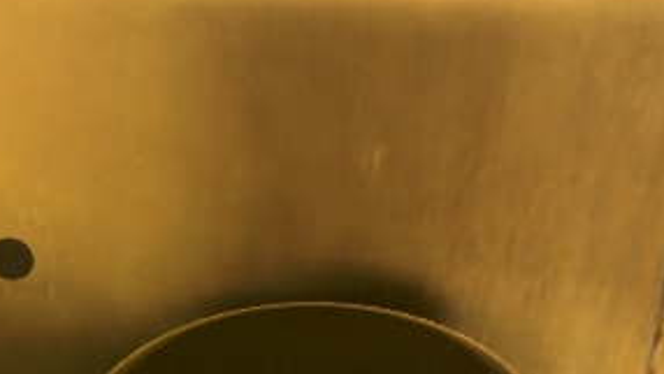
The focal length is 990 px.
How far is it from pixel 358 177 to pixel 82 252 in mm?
51

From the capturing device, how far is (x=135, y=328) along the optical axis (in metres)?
0.182

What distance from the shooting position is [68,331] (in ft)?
0.595

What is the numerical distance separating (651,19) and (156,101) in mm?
83

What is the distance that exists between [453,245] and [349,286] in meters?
0.020

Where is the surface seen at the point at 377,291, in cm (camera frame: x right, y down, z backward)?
(0.8, 1.9, -18.0)

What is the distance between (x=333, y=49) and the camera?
0.164 metres

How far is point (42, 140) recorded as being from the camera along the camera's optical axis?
168 mm

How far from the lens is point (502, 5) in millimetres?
162

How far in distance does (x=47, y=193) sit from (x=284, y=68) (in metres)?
0.048

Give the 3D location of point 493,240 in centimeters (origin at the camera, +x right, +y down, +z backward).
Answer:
(2.8, 0.9, -17.7)

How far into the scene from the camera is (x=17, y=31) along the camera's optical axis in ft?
0.528

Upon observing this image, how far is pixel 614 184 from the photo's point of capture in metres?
0.174

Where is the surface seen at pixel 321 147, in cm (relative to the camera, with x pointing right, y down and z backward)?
(-0.2, -0.7, -17.0)

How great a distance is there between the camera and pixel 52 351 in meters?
0.183

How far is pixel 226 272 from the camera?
17.8 cm

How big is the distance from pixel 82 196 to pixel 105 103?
0.70 inches
